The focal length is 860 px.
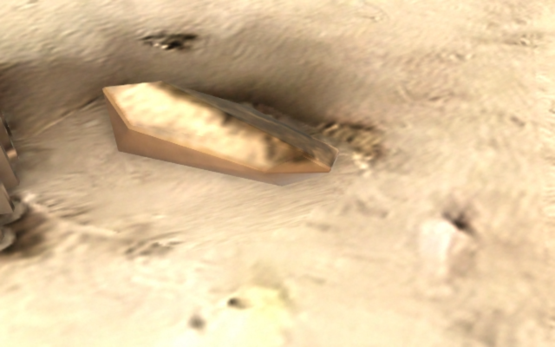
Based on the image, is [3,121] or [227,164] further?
[3,121]

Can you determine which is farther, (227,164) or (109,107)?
(109,107)

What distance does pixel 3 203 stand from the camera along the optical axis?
0.78m

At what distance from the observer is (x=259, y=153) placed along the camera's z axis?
29.65 inches

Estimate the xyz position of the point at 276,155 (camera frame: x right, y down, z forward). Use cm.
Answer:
(-0.1, -1.6, 75.0)

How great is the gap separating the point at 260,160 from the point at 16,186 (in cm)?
24.2

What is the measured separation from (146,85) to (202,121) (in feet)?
0.25

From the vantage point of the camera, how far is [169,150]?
0.78 m

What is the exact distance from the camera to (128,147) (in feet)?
2.67

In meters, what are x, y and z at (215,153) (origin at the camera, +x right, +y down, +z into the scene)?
(-0.055, -0.017, 0.758)

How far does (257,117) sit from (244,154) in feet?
0.23

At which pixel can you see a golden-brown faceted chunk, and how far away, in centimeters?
(189, 114), 78.4 centimeters

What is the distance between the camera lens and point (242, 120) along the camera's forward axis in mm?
779

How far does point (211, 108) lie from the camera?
31.00 inches

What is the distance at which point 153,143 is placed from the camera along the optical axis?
785 millimetres

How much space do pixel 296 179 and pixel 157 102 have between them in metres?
0.15

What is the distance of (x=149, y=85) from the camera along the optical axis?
811mm
